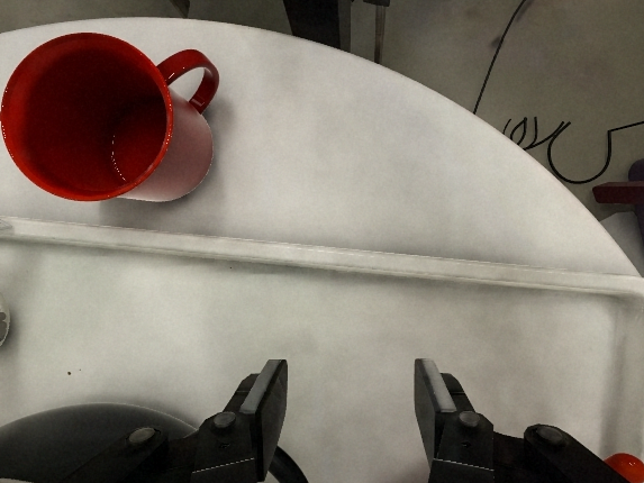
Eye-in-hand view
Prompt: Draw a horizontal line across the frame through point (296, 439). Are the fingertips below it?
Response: no

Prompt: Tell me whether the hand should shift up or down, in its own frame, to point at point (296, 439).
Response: down

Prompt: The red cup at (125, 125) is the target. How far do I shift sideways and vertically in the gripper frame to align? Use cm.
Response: 17.1 centimeters left / 12.2 centimeters up

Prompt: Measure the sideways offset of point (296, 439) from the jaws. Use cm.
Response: 4.4 centimeters left

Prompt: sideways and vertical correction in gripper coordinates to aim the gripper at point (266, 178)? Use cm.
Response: 6.7 centimeters left / 8.3 centimeters up

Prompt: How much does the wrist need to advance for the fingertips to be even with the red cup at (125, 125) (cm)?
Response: approx. 14.8 centimeters

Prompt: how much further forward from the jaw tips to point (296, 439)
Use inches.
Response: approx. 5.0 inches

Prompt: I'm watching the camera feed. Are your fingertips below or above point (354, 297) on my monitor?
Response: below

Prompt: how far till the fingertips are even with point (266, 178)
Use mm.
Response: approx. 149 millimeters

